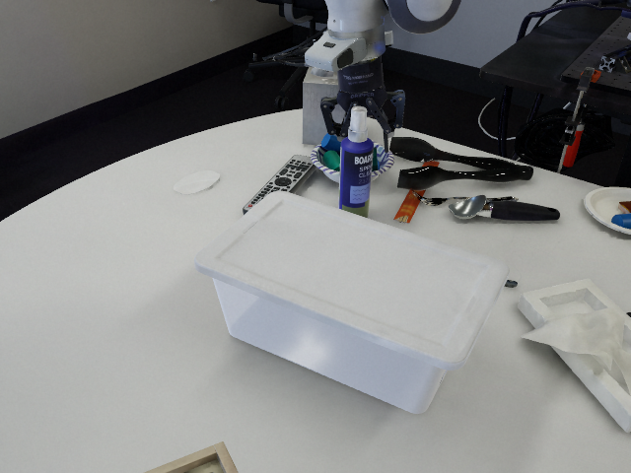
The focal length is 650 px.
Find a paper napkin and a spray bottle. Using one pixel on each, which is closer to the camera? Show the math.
Paper napkin: at (595, 332), depth ≈ 83.0 cm
Spray bottle: at (358, 173), depth ≈ 101.1 cm
Depths: 83.0 < 101.1
Closer to the camera: paper napkin
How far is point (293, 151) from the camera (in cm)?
127.0
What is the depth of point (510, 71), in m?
1.240
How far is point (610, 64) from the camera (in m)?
1.209
